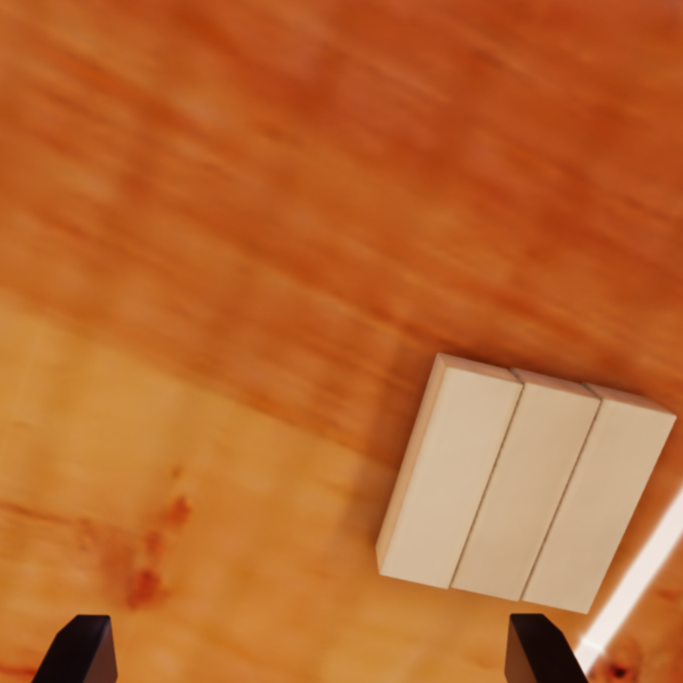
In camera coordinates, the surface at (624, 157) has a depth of 15.4 cm.
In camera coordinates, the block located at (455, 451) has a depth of 16.3 cm.
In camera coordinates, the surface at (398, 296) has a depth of 16.4 cm.
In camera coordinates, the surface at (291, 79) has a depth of 14.6 cm.
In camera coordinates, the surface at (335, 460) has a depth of 18.0 cm.
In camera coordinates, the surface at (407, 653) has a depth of 20.2 cm.
